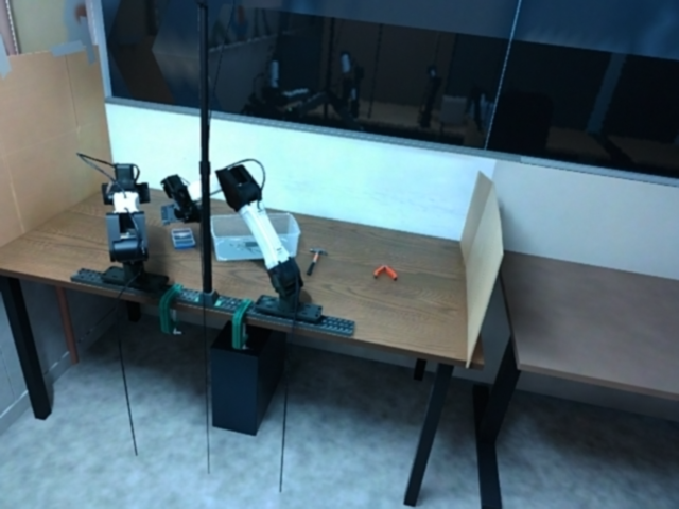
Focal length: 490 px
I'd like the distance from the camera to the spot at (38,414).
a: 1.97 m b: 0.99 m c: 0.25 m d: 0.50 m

a

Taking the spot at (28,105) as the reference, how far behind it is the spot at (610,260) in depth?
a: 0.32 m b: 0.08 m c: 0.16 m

a

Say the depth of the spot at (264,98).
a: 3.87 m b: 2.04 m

b

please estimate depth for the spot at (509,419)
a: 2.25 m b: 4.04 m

a

